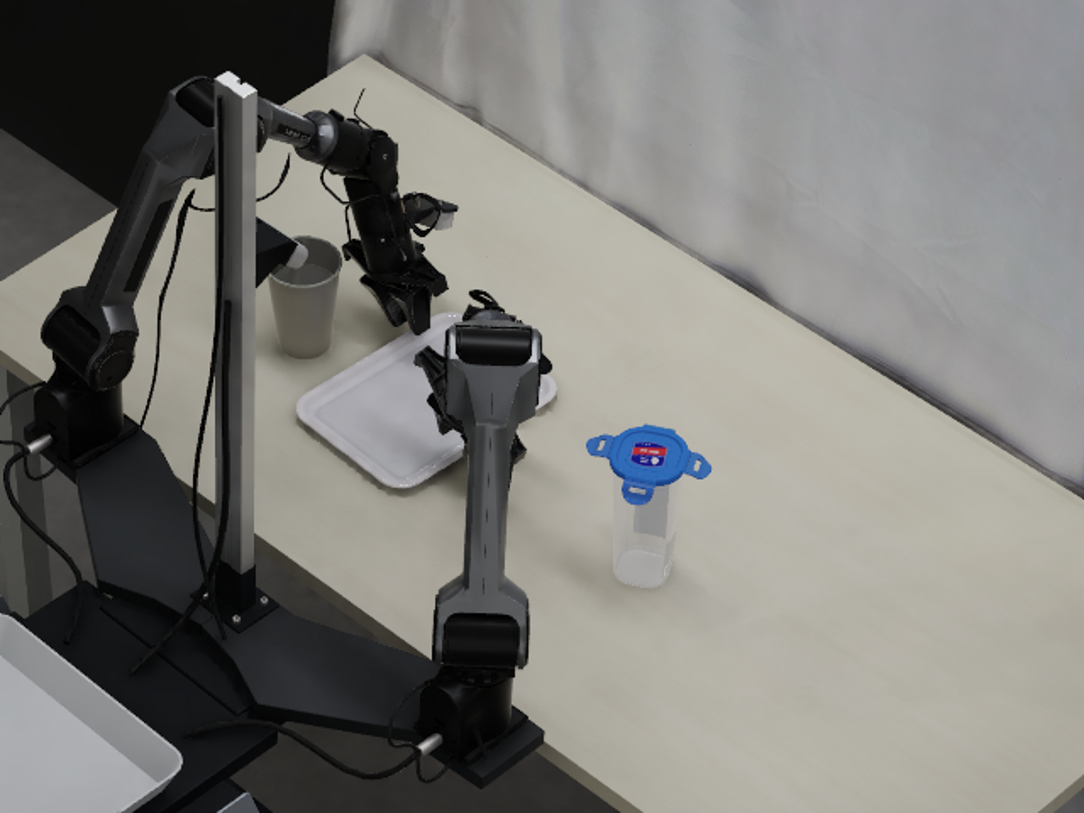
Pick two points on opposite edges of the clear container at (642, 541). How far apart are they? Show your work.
Actual size ≈ 6.7 cm
Edges: (613, 529), (675, 532)
Size in pixels = √((675 − 613)² + (532 − 529)²) = 62 px
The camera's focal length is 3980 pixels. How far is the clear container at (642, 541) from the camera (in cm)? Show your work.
Depth = focal length × actual size / size in pixels = 3980 × 6.7 / 62 = 430.1 cm
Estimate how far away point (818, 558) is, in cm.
434.6
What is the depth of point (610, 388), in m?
4.54
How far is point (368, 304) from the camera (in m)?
4.63
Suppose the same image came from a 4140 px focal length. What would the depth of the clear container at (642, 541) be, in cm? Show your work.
Depth = focal length × actual size / size in pixels = 4140 × 6.7 / 62 = 447.4 cm
